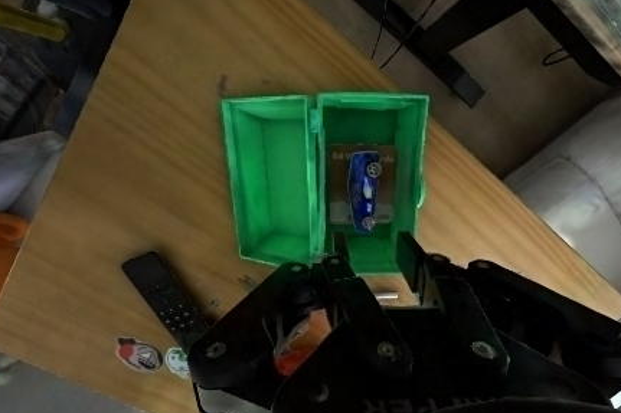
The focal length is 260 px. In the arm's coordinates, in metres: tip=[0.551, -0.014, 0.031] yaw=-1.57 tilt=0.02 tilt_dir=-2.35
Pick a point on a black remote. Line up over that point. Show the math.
Black remote: pixel (149, 282)
Spot straight below the gripper: (361, 223)
Error right in the picture ≈ -0.213 m
Error up in the picture ≈ -0.084 m
Picture right, in the arm's axes = (cos(yaw), sin(yaw)) = (cos(-1.57), sin(-1.57)) = (0.001, -1.000)
Picture up, in the arm's axes = (-sin(yaw), cos(yaw)) = (1.000, 0.001)
Move = error right · picture right + error up · picture up = -0.213 · (0.001, -1.000) + (-0.084) · (1.000, 0.001) = (-0.084, 0.213) m
Goal = tip + move = (0.551, -0.014) + (-0.084, 0.213) = (0.467, 0.199) m
Length of the move = √((-0.084)² + 0.213²) = 0.229 m
Already lined up (within 0.02 m)? 0.229 ≥ 0.02, so no
